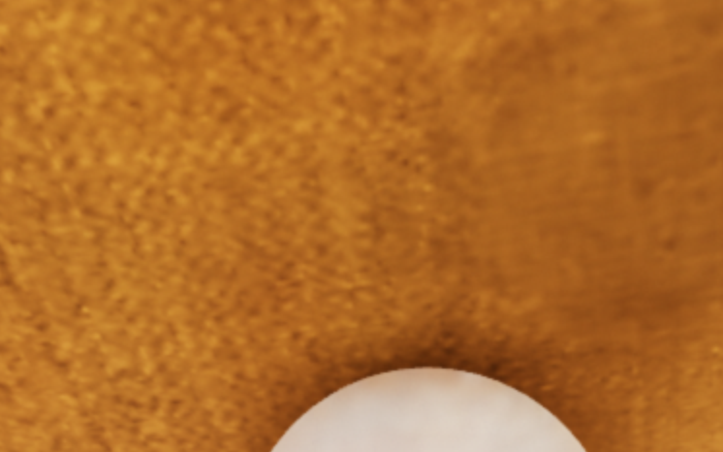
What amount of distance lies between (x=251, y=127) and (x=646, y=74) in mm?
35

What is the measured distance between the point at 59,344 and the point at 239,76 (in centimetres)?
3.7

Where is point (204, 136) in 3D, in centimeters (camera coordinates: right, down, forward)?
(-1.4, -0.8, 9.4)

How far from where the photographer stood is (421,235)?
99 millimetres

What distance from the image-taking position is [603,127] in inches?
3.63

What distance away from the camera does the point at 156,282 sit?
10.3cm

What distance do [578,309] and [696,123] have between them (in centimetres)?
2.2

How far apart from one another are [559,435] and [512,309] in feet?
0.05

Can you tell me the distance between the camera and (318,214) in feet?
0.32

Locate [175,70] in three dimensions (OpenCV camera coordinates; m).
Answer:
(-0.016, -0.013, 0.090)

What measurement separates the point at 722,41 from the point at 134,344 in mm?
64

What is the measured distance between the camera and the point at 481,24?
88mm

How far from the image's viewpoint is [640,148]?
93 mm

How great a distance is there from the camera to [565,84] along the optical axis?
90 millimetres

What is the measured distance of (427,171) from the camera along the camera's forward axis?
0.10m

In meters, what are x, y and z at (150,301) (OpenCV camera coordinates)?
(-0.021, 0.008, 0.104)

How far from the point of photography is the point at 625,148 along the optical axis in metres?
0.09
